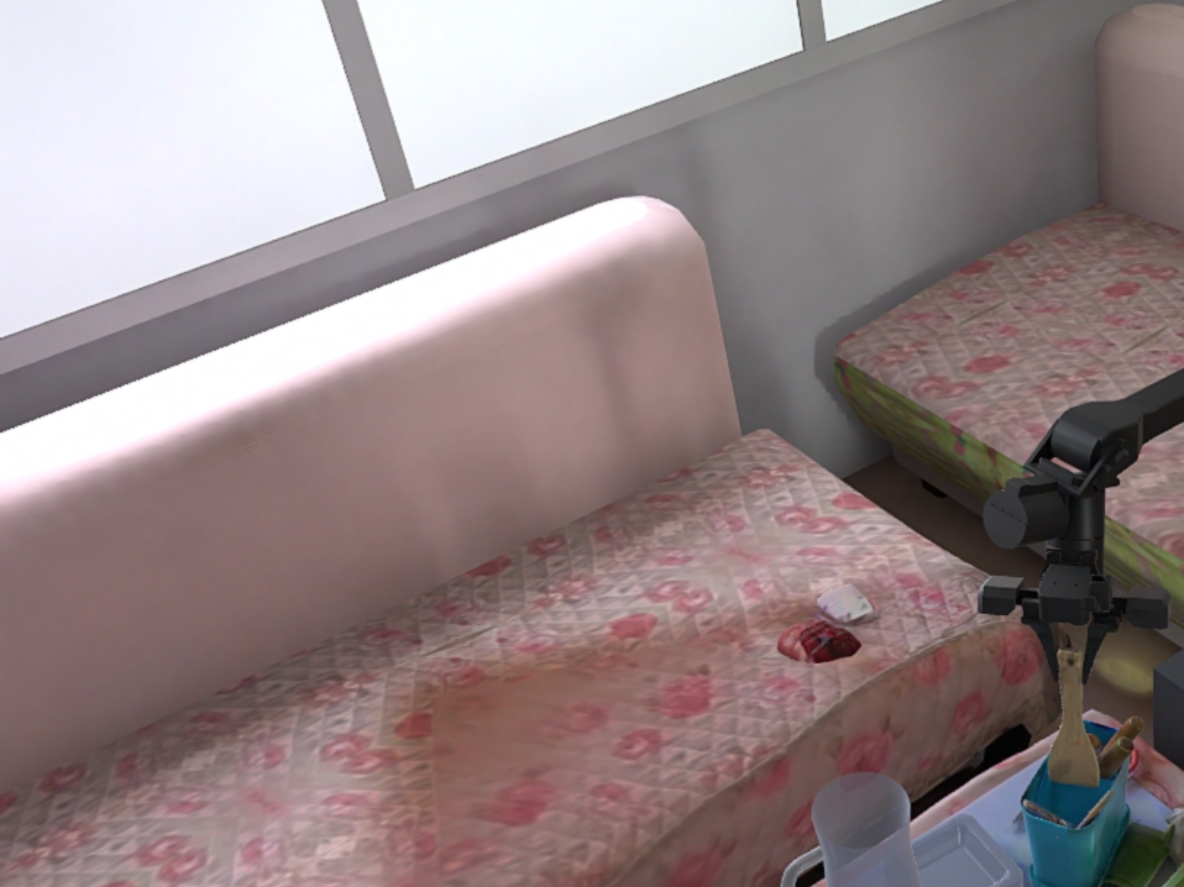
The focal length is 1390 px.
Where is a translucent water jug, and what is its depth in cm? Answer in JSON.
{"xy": [866, 867], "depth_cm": 138.8}
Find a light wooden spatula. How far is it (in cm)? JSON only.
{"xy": [1076, 764], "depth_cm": 148.6}
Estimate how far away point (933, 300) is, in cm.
286.5
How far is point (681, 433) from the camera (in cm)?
244.3
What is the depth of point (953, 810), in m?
1.668
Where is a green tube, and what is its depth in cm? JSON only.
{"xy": [1124, 876], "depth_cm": 151.0}
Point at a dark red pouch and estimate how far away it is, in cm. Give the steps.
Pixel: (822, 649)
Edge pixels: (777, 641), (860, 641)
Size in the image = 860 - 777 = 83 px
Real size ≈ 12.2 cm
Depth = focal length × real size / size in the image = 1390 × 12.2 / 83 = 204.3 cm
